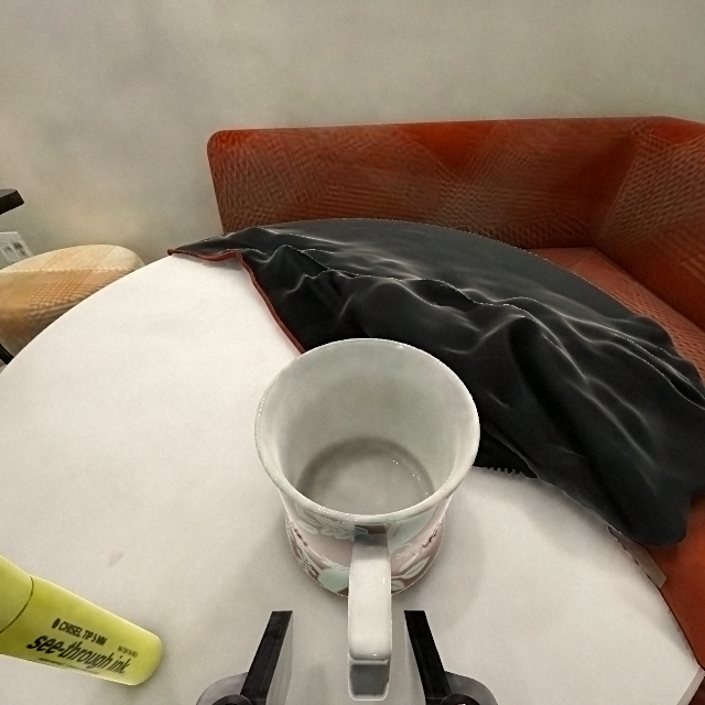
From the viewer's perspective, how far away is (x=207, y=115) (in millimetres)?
974

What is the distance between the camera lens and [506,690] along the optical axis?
0.467 ft

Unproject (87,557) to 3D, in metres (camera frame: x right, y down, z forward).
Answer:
(-0.145, 0.112, 0.184)

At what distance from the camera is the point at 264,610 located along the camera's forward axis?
0.541ft

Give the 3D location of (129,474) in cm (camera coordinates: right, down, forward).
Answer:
(-14.7, 8.0, 22.2)

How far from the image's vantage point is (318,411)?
191 millimetres

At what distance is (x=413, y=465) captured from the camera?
0.212m

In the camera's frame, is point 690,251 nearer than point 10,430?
No

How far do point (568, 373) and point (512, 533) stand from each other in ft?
0.330

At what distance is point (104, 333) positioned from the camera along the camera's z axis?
1.115 feet

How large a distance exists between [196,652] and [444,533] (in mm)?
133

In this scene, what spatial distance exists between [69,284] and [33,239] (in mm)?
477

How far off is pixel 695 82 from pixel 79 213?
190.7 centimetres

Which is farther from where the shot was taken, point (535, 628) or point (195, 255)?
point (195, 255)

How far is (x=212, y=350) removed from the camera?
0.315 meters

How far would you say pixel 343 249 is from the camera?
0.443 m

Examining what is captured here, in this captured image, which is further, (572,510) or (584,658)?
(572,510)
